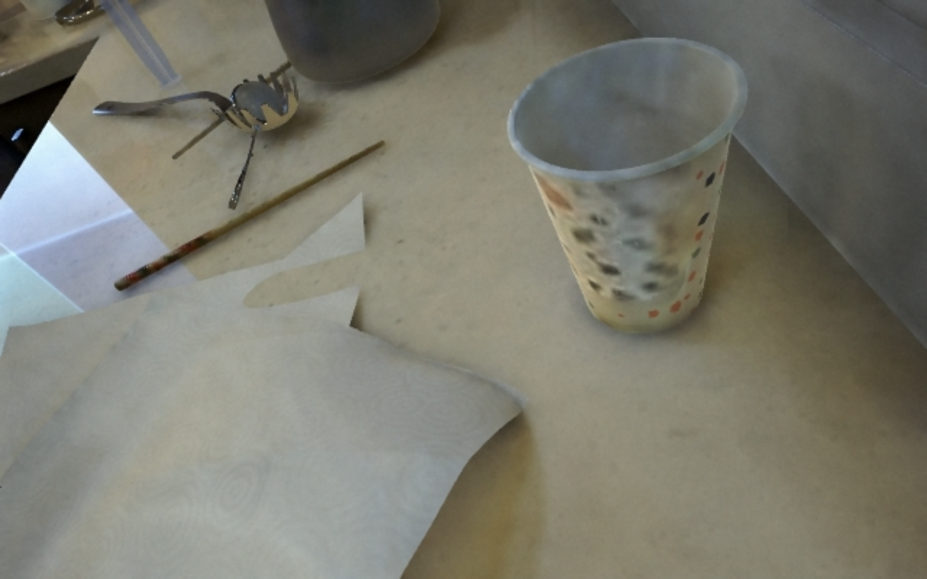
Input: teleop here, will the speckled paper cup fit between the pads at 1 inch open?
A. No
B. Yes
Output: A.
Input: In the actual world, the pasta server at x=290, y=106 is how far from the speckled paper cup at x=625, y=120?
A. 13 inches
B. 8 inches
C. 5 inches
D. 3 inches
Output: A.
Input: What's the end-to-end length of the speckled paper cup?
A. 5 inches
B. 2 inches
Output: A.
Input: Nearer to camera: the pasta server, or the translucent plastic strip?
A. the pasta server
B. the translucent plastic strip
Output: A.
